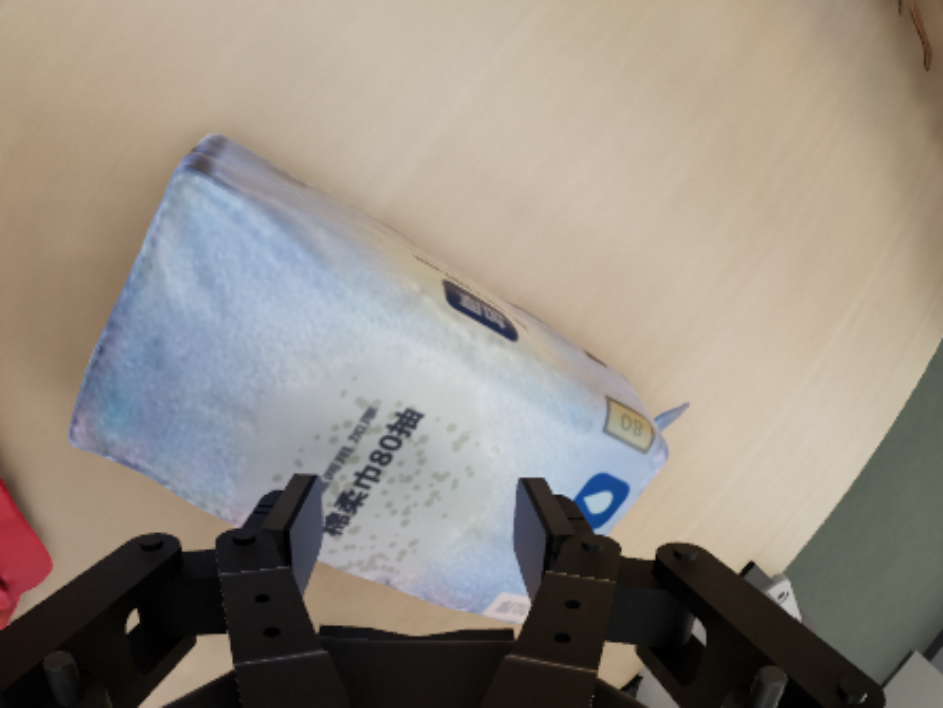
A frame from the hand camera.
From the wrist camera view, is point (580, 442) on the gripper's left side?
No
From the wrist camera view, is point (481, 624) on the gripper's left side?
No
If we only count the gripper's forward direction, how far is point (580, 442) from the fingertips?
Around 6.0 cm
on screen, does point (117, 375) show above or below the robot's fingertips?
Above
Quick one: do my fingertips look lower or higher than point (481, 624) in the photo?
Higher
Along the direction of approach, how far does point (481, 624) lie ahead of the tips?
Around 15.1 cm
